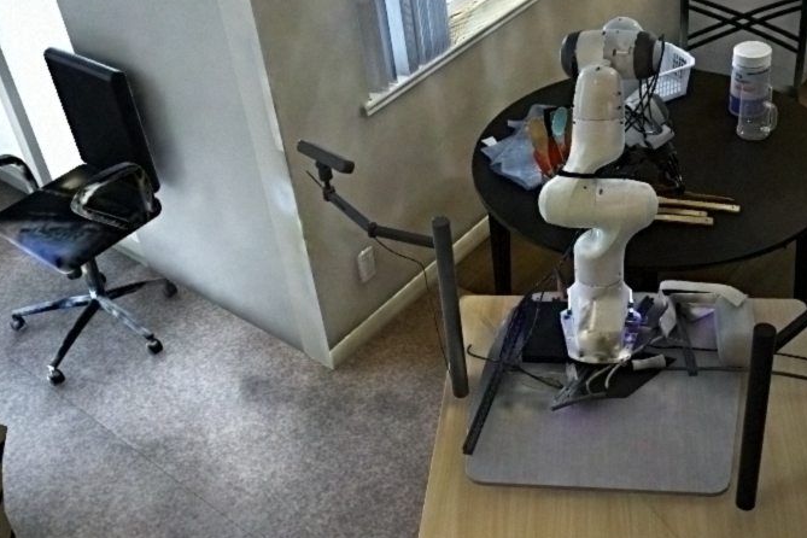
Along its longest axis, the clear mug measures 0.17 metres.
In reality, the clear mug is 0.11 metres wide.
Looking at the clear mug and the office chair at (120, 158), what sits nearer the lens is the clear mug.
